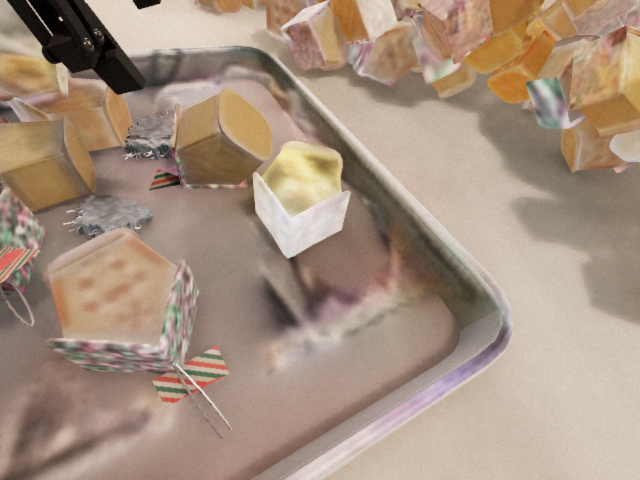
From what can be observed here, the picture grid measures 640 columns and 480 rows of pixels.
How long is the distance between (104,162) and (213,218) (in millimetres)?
119

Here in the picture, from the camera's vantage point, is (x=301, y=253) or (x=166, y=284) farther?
(x=301, y=253)

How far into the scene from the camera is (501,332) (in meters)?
0.185

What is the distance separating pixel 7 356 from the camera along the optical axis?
0.185 meters

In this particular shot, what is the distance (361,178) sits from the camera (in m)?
0.286

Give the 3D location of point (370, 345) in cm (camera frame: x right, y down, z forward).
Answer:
(3.2, 6.7, 21.2)

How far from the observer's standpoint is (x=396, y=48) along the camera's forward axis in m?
0.399

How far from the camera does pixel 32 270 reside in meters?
0.219

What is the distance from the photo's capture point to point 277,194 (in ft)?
0.753

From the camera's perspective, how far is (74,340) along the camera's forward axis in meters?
0.153

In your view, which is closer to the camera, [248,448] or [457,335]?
[248,448]

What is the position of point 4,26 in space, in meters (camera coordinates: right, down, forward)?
(-0.200, -0.135, 0.210)

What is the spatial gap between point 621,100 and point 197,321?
1.222ft

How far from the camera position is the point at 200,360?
18.7cm

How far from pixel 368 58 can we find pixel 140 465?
43.4 cm

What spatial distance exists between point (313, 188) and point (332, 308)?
0.085m

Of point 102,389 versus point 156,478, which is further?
point 102,389
